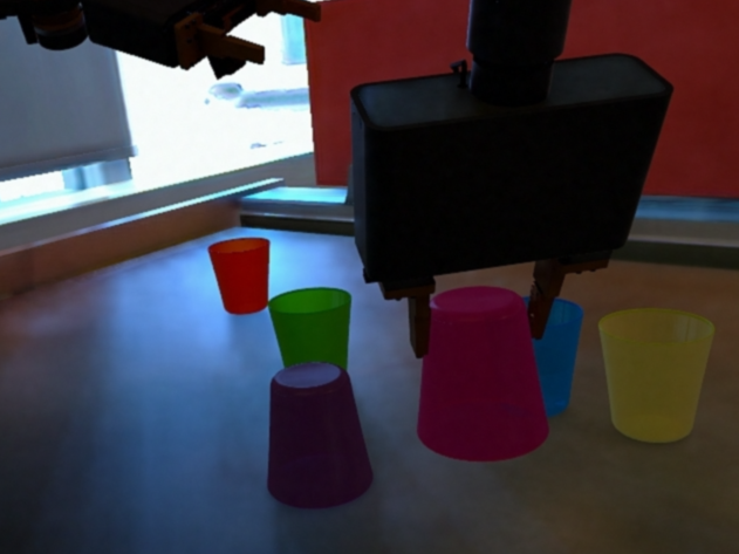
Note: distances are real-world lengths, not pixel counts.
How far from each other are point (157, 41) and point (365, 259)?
1.067ft

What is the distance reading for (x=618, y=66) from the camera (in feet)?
1.287

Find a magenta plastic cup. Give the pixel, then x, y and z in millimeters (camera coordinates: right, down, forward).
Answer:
(494, 385), at (69, 61, 445)

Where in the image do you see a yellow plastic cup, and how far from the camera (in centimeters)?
[645, 378], 58.5 centimeters

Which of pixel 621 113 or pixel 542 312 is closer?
pixel 621 113

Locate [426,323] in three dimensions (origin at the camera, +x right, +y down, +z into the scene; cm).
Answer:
(3.2, 2.6, 44.7)

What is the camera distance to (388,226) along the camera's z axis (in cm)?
37.7

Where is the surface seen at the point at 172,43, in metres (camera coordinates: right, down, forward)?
(-0.155, -0.184, 0.615)

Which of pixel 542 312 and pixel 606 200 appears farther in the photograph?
pixel 542 312

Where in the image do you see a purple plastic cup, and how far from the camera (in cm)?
(332, 432), 53.8 cm

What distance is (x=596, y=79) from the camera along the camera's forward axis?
0.382 m

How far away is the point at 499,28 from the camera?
1.107 feet

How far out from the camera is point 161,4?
0.618 metres

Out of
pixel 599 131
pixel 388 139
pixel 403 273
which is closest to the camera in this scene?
pixel 388 139

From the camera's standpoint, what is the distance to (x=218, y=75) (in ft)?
2.262

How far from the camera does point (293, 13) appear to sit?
66.9cm

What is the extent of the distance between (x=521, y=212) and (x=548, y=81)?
0.208 ft

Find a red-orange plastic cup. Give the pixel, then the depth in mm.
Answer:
[250, 260], 948 mm

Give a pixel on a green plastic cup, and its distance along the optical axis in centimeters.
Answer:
(302, 339), 70.5 centimeters

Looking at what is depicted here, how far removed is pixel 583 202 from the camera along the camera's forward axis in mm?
396

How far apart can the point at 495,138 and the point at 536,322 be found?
0.144m

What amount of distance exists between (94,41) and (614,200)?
46.4 centimetres
